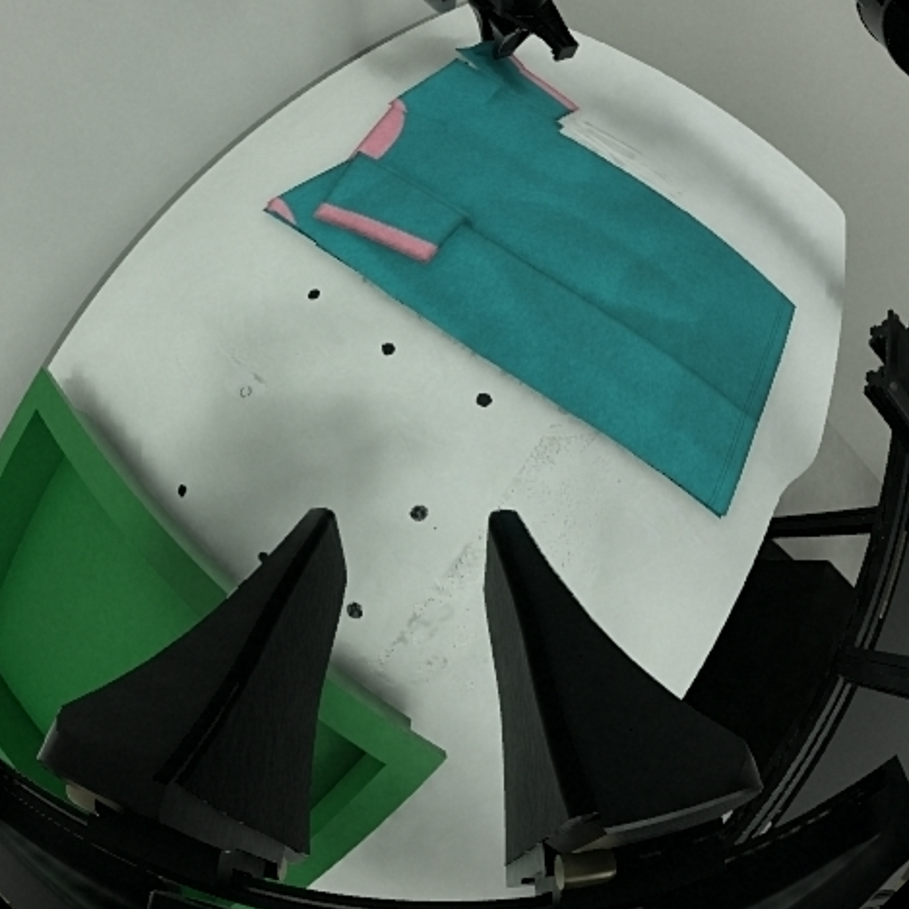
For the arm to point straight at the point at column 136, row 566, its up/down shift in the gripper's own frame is 4.9 inches down.
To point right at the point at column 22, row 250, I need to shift 12.4 inches to the left and 3.9 inches up.
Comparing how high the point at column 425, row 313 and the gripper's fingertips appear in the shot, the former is higher.
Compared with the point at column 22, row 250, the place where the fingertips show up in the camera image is lower.
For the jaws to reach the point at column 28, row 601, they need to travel 13.3 inches to the left, 6.1 inches down and 2.2 inches forward.
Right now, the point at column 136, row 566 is 10.1 inches from the gripper tips.
